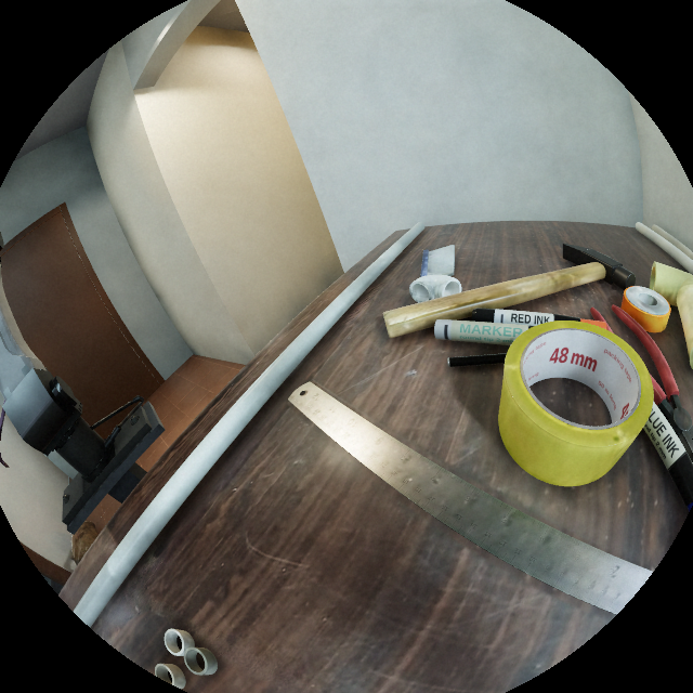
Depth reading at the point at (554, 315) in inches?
Approximately 7.1 inches
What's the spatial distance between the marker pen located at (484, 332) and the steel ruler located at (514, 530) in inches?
Approximately 6.2 inches
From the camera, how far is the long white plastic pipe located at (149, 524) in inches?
Approximately 5.4 inches
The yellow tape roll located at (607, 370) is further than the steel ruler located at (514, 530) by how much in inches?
Approximately 0.8 inches
